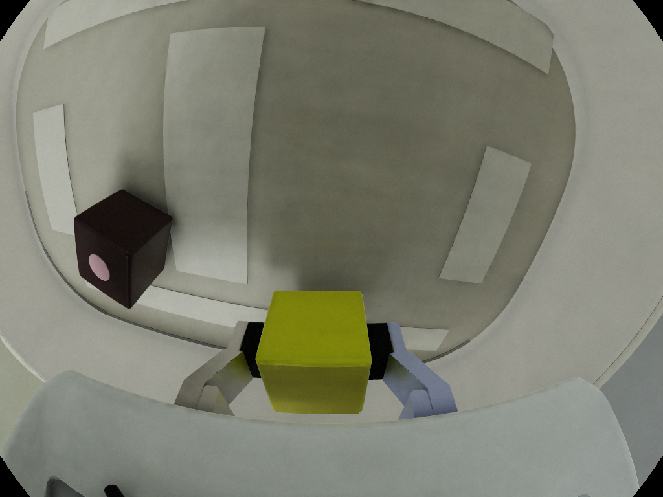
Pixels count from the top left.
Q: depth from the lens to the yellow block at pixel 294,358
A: 7.6 cm
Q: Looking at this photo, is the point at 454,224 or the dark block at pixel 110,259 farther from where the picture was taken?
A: The point at 454,224
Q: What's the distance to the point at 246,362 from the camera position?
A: 9.0 cm
